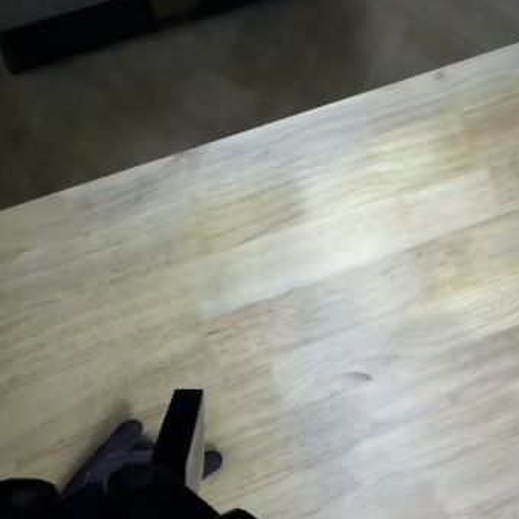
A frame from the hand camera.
- jaws-to-pixel column 261, row 150 translation: 3.2 cm left, 4.7 cm up, 38.0 cm forward.
- pixel column 464, row 248 lateral displacement relative to the gripper: 14.9 cm right.
- pixel column 403, row 95 alignment move from the gripper axis: 8.9 cm right, 9.1 cm up.
